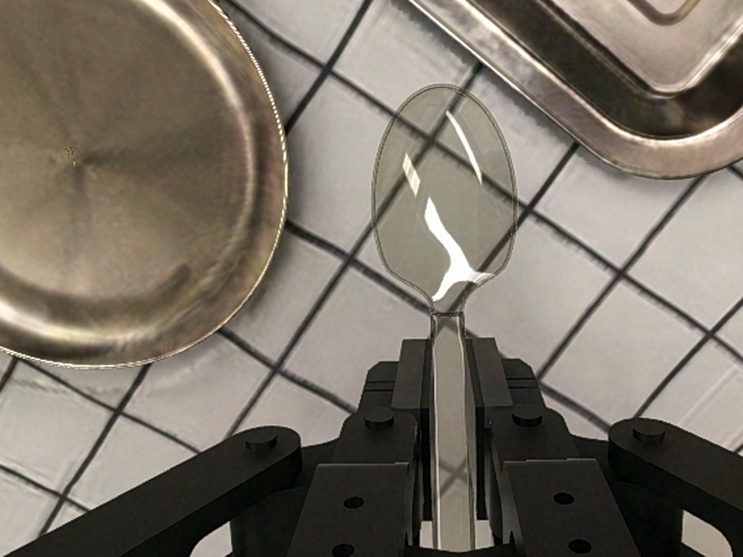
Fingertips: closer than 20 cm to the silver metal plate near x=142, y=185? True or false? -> true
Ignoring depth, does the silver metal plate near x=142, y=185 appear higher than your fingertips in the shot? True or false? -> true
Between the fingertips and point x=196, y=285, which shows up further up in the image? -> point x=196, y=285
